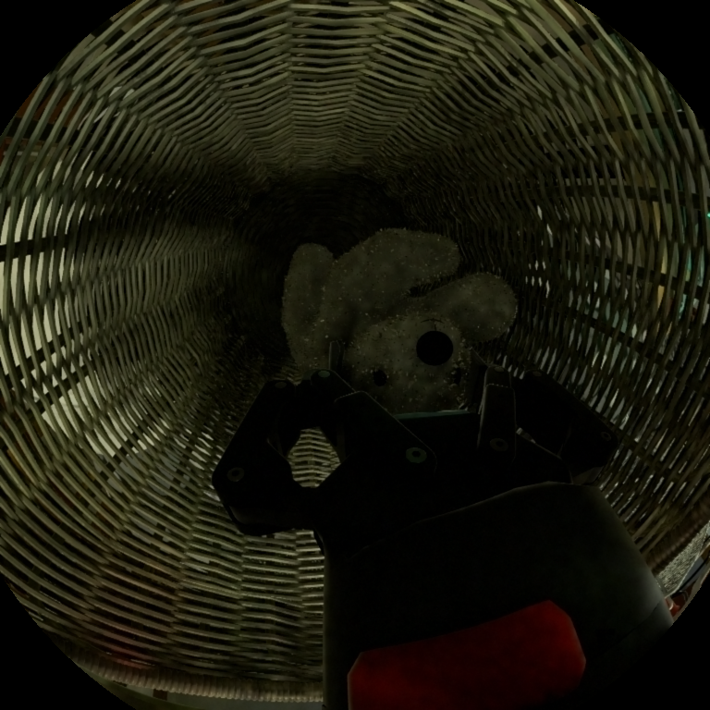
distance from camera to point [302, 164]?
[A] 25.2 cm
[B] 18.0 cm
B
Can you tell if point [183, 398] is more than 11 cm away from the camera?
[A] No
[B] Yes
B
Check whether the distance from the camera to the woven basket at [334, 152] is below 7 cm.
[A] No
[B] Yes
A
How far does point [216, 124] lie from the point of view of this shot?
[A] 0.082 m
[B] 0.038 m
A
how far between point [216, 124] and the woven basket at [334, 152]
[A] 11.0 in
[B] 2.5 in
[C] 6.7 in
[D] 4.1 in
D
